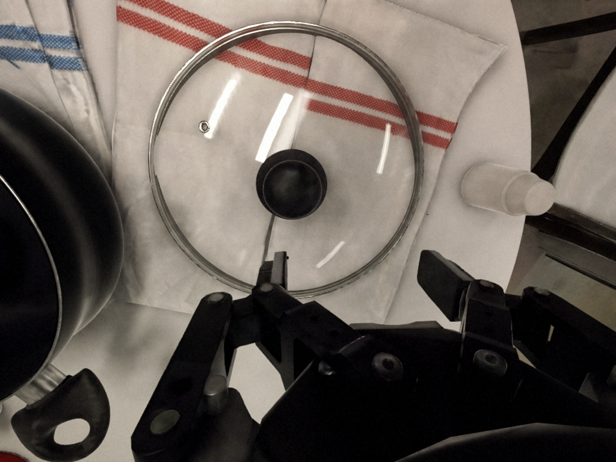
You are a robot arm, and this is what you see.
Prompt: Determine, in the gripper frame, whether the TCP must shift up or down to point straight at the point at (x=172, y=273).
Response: In the tool frame, the vertical direction toward the point at (x=172, y=273) is down.

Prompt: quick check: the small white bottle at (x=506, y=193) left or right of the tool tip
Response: My answer: right.

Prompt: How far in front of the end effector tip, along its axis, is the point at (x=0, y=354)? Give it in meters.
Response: The point at (x=0, y=354) is 0.069 m ahead.

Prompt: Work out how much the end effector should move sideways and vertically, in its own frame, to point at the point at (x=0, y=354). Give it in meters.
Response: Move the gripper 0.301 m left and 0.121 m down.

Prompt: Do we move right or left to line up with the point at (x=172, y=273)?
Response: Confirmed: left.

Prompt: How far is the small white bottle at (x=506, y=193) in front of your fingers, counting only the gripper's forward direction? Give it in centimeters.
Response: 7.0 cm along the approach axis.

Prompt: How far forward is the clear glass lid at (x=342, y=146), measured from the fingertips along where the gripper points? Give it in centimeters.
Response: 9.0 cm.

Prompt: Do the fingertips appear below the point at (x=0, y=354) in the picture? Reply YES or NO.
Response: NO.

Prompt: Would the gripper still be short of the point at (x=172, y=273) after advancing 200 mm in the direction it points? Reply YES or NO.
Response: NO

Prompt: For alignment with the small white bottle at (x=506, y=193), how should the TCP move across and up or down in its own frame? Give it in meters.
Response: You'd move 0.143 m right and 0.022 m up.

